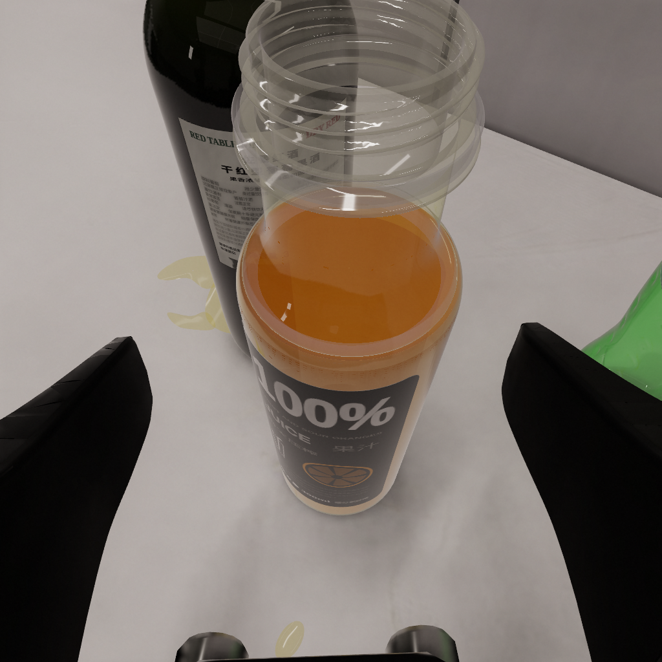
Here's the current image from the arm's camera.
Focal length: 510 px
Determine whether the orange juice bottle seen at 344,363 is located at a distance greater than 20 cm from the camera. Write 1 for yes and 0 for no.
0
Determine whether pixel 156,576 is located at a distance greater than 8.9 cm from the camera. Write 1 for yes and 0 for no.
1
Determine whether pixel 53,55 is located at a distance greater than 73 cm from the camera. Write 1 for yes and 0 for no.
0
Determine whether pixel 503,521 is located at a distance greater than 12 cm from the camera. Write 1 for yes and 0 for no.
1
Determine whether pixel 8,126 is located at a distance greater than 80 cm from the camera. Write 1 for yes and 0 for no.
0
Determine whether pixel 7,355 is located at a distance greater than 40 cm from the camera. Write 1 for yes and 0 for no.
0
